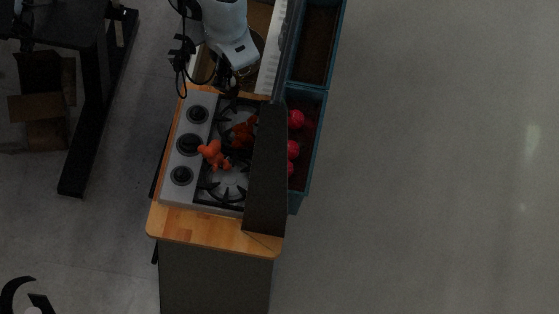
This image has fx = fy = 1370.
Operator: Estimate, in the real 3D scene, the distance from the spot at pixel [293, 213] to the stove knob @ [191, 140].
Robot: About 29 cm
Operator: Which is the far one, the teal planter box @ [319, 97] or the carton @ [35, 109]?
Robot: The carton
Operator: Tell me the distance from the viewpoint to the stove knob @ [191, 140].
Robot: About 299 cm
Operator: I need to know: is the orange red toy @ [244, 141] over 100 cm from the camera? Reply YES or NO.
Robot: YES
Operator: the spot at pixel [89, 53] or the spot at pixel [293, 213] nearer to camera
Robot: The spot at pixel [293, 213]
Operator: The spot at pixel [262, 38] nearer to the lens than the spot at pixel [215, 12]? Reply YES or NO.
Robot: NO
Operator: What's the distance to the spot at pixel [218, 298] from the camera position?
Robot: About 324 cm
